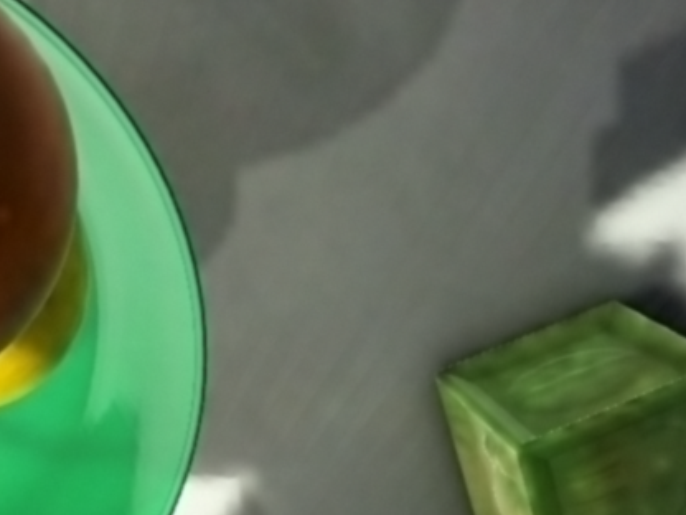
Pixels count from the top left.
The range from the camera to the point at (x=291, y=266) is 29 cm.
Going straight from the point at (x=615, y=388) to the light green block @ (x=591, y=481) covers 2 cm.
The light green block @ (x=591, y=481) appears at a camera distance of 26 cm.
Looking through the camera, the point at (x=83, y=18) is about 26 cm away.
Seen from the camera, the point at (x=319, y=294) lies at a depth of 29 cm.
The real-world distance between the point at (x=512, y=15) and the point at (x=635, y=184) is approximately 6 cm.
